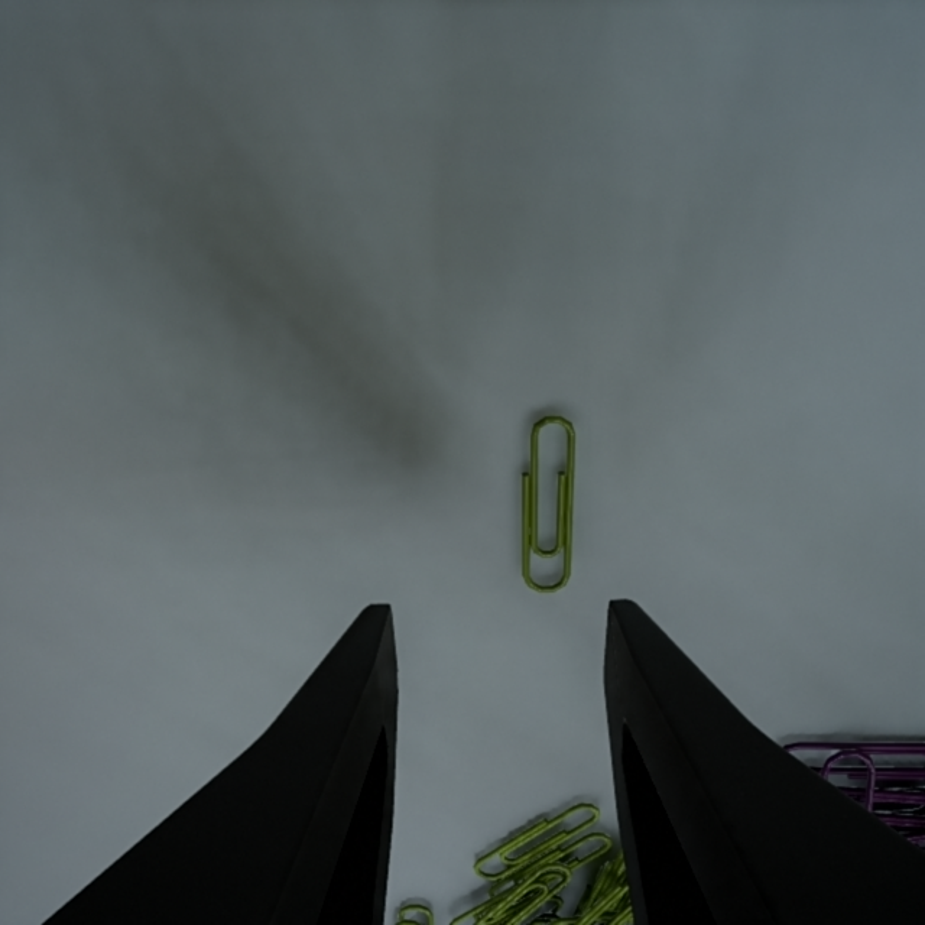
Q1. Find the distance between the purple clip seen at x=870, y=768 and the camera. Give it in cm.
A1. 16.1

Q2. I need the approach-axis distance from the fingertips to the green clip seen at x=564, y=538. Give it in cm.
A2. 2.5

Q3. Looking at the image, how far left or right of the fingertips is the purple clip seen at x=870, y=768 in cm? Positive means left.
A3. -6.8

Q4. What's the approach distance from the fingertips to pixel x=885, y=768 in cm?
A4. 2.5

Q5. Sideways move to line up with the green clip seen at x=564, y=538, please. Give it in cm. Positive means left.
A5. -1.1

Q6. Pixel x=599, y=880, left of the hand or right of it?
A6. right

Q7. Depth estimate for pixel x=599, y=880, please. Give it in cm.
A7. 18.1

